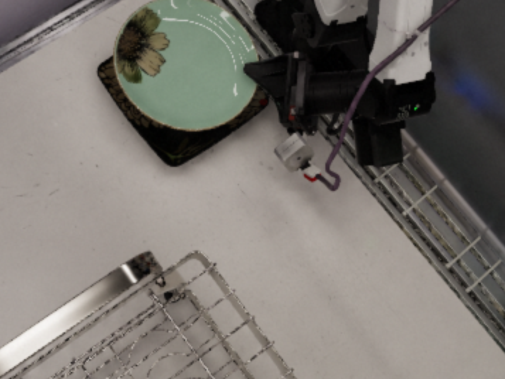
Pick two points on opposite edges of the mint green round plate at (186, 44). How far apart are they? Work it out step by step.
Actual size ≈ 18.7 cm
Edge pixels: (113, 63), (246, 63)
Size in pixels = 246 - 113 = 133 px
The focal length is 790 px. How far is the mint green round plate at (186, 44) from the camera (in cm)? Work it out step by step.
Distance from the camera = focal length · actual size / size in pixels = 790 · 18.7 / 133 = 111.1 cm
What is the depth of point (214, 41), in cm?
112.2
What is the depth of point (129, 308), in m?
1.067
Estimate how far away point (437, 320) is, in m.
1.150
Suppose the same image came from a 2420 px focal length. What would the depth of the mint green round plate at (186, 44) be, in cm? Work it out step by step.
Distance from the camera = focal length · actual size / size in pixels = 2420 · 18.7 / 133 = 340.3 cm
